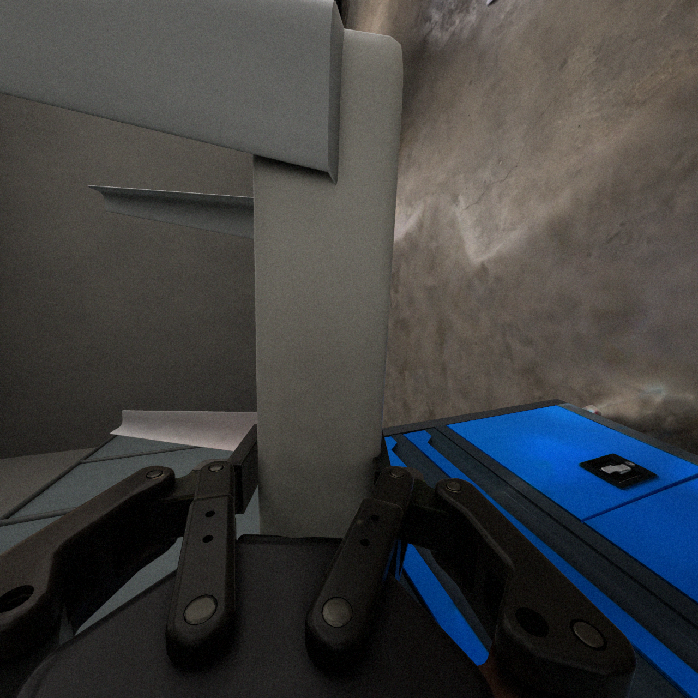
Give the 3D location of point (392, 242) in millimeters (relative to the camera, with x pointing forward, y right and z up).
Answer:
(118, 16, 39)

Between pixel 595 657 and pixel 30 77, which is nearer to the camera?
pixel 595 657

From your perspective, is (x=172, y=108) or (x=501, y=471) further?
(x=501, y=471)

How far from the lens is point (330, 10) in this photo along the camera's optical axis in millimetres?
99

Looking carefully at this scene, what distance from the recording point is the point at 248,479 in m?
0.131

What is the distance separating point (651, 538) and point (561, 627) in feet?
2.249

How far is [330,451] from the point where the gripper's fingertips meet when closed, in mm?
35

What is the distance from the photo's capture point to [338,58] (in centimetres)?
10.3

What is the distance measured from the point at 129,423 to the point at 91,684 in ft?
1.966

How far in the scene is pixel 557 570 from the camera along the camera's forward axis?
0.254 feet

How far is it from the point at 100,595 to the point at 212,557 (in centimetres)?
4.7

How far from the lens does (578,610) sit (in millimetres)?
68

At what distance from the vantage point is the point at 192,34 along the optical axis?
95 mm

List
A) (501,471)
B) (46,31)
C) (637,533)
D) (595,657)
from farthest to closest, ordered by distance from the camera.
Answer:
(501,471)
(637,533)
(46,31)
(595,657)

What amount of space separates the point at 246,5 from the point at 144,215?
1.602 feet

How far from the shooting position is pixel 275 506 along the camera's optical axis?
134 millimetres

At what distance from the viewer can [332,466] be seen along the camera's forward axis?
0.131m

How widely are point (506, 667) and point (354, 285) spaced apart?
0.345 feet

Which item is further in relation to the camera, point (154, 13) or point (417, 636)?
point (154, 13)

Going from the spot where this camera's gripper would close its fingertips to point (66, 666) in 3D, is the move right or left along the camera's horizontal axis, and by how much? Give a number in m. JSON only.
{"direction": "left", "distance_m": 0.034}

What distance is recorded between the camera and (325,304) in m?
0.119

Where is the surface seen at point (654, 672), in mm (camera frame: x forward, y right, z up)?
(346, 325, -343)

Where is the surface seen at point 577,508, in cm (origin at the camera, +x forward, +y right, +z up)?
(58.2, 40.9, -28.5)

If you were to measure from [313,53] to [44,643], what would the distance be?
16.1cm

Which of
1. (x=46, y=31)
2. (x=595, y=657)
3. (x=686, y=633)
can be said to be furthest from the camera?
(x=686, y=633)

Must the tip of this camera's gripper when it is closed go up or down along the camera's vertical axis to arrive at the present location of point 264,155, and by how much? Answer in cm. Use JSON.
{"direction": "up", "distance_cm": 10.9}

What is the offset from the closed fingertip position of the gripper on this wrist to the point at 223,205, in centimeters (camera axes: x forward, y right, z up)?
(28.8, -16.0, 24.6)
